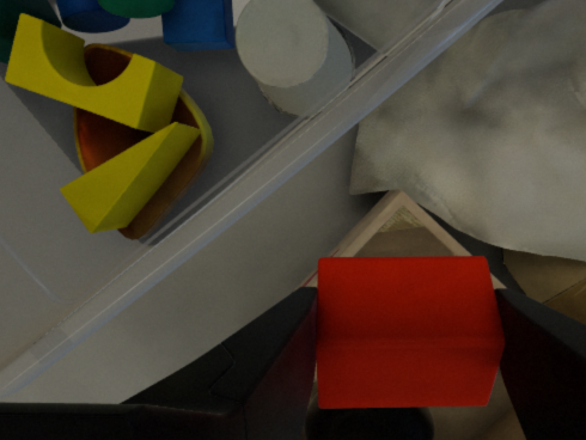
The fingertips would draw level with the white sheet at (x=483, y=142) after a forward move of 9.0 centimeters.
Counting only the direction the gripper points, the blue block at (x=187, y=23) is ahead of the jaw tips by 13.6 centimeters.
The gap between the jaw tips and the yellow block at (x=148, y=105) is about 15.2 centimeters.
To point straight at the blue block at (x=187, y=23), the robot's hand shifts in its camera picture up.
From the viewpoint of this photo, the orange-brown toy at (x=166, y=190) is 23.0 centimeters away.
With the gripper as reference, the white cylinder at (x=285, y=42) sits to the left.
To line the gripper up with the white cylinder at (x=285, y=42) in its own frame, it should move 3.9 centimeters left and 6.1 centimeters up.
